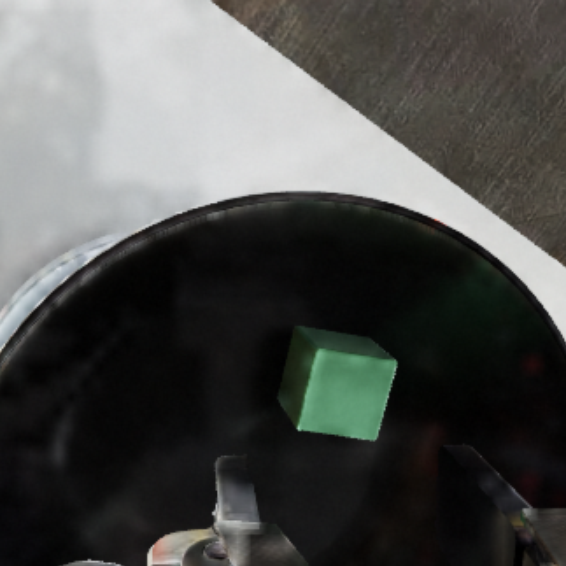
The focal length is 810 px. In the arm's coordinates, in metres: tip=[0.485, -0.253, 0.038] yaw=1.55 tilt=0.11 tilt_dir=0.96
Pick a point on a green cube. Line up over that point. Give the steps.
Green cube: at (326, 361)
Going straight down, the gripper lands at: (259, 354)
Error right in the image: about 0.015 m
Error up in the image: about 0.004 m
Image right, in the arm's axes = (cos(yaw), sin(yaw)) = (cos(1.55), sin(1.55)) = (0.021, 1.000)
Image up, in the arm's axes = (-sin(yaw), cos(yaw)) = (-1.000, 0.021)
Move = error right * image right + error up * image up = 0.015 * (0.021, 1.000) + 0.004 * (-1.000, 0.021) = (-0.004, 0.015) m
Goal = tip + move = (0.485, -0.253) + (-0.004, 0.015) = (0.481, -0.238) m
Distance to move = sqrt((-0.004)^2 + 0.015^2) = 0.016 m
Already lined up (within 0.02 m)? 0.016 < 0.02, so yes
